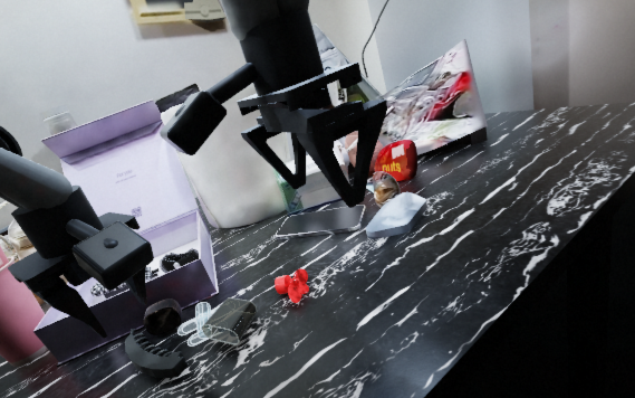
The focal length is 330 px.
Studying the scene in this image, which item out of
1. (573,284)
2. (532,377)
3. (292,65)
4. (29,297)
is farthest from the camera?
(532,377)

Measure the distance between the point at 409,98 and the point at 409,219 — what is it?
1.261ft

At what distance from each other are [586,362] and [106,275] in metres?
0.97

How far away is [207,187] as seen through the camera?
0.61 metres

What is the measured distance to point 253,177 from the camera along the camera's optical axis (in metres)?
0.60

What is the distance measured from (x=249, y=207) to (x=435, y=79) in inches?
20.29

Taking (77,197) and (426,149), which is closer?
(77,197)

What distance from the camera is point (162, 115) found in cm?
58.1

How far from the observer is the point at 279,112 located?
24.2cm

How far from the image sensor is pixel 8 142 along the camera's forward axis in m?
0.23

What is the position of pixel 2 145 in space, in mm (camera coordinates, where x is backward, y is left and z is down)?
(-227, 237, -40)

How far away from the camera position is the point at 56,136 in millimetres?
600

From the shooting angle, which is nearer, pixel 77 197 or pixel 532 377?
pixel 77 197

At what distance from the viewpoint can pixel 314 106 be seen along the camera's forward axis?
287 millimetres

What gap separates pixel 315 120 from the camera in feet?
0.70

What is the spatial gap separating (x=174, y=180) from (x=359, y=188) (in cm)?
49.4

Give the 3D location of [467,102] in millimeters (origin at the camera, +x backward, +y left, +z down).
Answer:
(-716, -296, -194)
